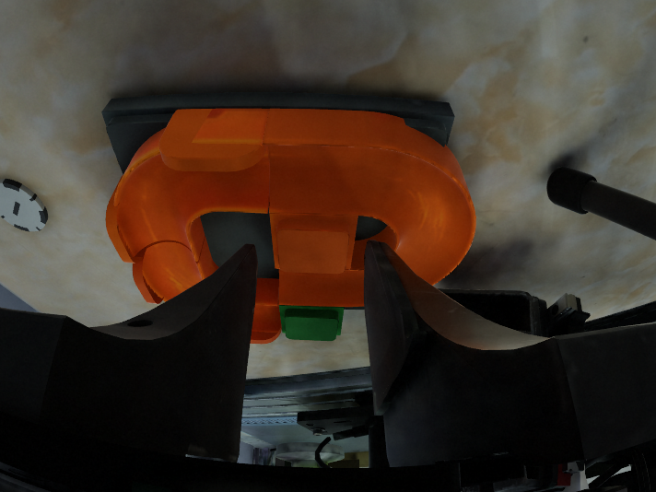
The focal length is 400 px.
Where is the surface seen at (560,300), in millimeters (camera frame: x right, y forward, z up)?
(117, 179, -28)

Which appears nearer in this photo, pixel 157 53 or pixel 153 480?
pixel 153 480

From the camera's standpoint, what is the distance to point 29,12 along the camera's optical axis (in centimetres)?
9.9

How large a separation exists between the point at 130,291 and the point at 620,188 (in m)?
0.295

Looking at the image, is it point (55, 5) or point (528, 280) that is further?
point (528, 280)

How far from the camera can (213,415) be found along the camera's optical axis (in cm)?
9.0

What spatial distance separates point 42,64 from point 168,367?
134mm

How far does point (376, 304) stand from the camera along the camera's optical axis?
0.120 meters

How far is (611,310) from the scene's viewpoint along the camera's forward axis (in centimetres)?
26.5

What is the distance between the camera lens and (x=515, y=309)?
201 millimetres

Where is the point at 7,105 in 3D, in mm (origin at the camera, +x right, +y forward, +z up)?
(-140, 129, 60)

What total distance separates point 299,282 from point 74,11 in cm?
15.0

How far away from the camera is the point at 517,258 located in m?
0.210

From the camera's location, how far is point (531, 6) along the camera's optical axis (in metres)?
0.104

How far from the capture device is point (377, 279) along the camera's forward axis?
4.79 inches

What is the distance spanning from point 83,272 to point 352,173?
0.194 meters

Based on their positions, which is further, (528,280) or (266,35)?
(528,280)

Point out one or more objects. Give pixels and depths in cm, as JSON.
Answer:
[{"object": "orange curved toy", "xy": [314, 177], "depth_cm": 14.0}, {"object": "orange marble run bend", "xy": [209, 141], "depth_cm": 11.6}, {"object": "dark grey plate", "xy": [144, 117], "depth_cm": 12.8}, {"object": "green block", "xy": [322, 323], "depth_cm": 19.6}]
